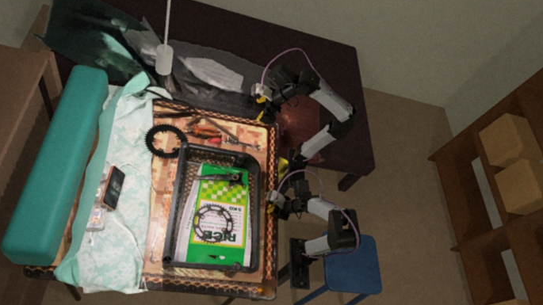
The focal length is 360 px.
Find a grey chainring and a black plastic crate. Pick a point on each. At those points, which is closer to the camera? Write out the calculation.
Grey chainring: at (193, 226), depth ~ 141.0 cm
Black plastic crate: at (255, 169), depth ~ 159.4 cm
Depths: 141.0 < 159.4
Closer: grey chainring
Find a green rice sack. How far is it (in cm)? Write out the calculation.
Pixel: (230, 196)
Opposite edges: (183, 210), (250, 217)
Apparent size = sqrt((250 - 183)**2 + (217 - 210)**2) = 67 px
Physical size ~ 27.1 cm
Distance = focal length * physical size / apparent size = 360 * 27.1 / 67 = 145.6 cm
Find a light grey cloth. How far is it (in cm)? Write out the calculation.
Pixel: (192, 65)
Opposite edges: (184, 63), (242, 82)
Apparent size = sqrt((242 - 184)**2 + (82 - 63)**2) = 61 px
Physical size ~ 32.7 cm
Distance = focal length * physical size / apparent size = 360 * 32.7 / 61 = 193.0 cm
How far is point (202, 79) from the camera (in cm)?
194.6
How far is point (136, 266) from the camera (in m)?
1.273
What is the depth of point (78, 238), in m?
1.148
